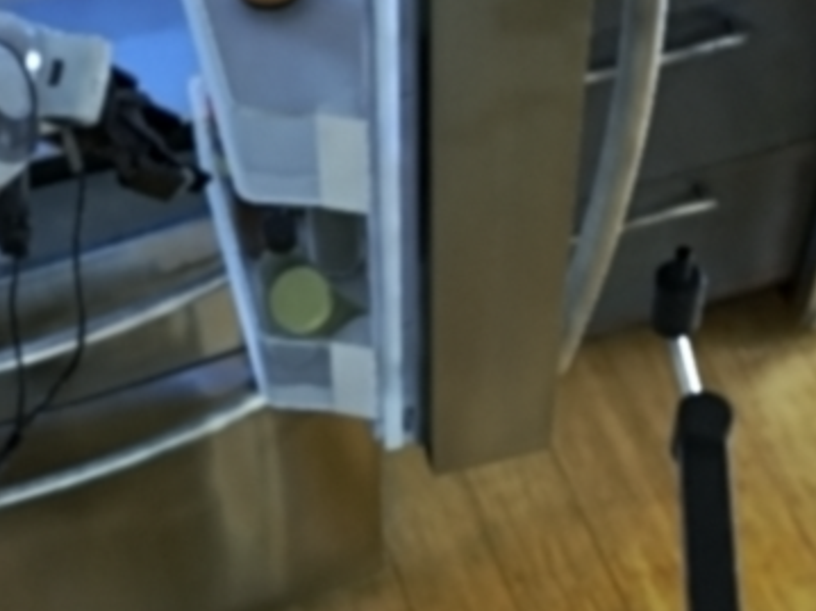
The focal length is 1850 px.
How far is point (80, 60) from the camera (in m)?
1.356
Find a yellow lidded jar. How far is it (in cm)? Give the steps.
Position in the image: (296, 289)
Edge pixels: (276, 281), (340, 328)
Size in the image = sqrt((340 - 276)^2 + (328 - 281)^2) = 79 px
Real size: about 6.6 cm
Depth = focal length * real size / size in the image = 1850 * 6.6 / 79 = 154.6 cm
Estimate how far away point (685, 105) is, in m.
2.293
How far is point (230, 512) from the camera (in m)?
2.236
